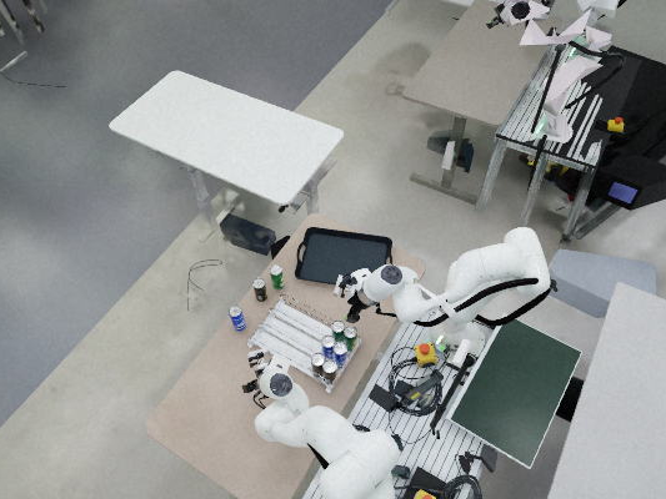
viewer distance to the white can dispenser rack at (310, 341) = 2.13 meters.
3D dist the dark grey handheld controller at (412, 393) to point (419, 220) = 1.76 meters.
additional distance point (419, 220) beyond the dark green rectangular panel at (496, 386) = 1.55 meters.
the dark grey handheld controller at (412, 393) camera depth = 2.11 meters.
